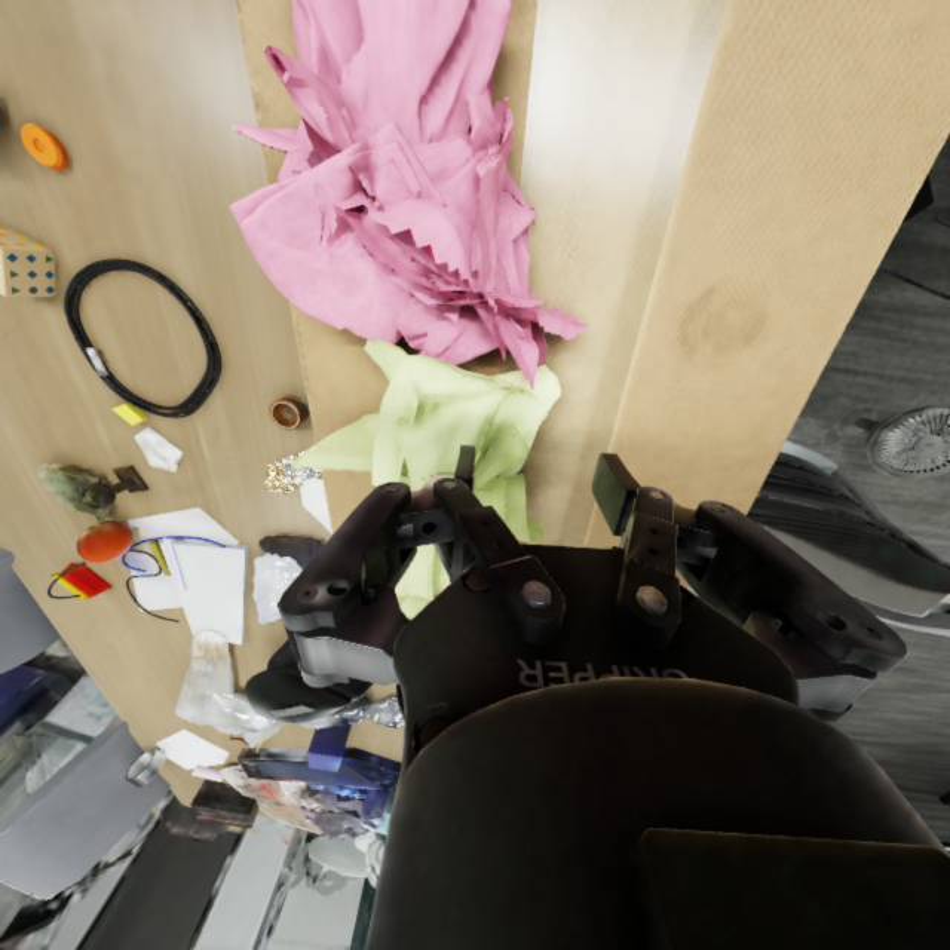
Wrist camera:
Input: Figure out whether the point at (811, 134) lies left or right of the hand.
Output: right
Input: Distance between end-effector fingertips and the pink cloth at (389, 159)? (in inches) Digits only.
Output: 5.4
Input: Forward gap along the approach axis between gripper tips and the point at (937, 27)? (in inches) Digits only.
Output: 3.3
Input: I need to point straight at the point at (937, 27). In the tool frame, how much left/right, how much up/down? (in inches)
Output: 6.9 to the right, 7.1 up
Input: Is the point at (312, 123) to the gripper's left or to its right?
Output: left
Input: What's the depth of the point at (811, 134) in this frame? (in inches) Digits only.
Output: 6.9
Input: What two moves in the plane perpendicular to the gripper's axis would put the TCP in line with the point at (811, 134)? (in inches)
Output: 5.4 to the right, 5.7 up
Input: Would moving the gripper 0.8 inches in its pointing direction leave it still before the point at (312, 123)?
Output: no
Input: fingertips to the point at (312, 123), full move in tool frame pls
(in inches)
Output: 3.4 to the left, 5.1 up, 0.4 forward
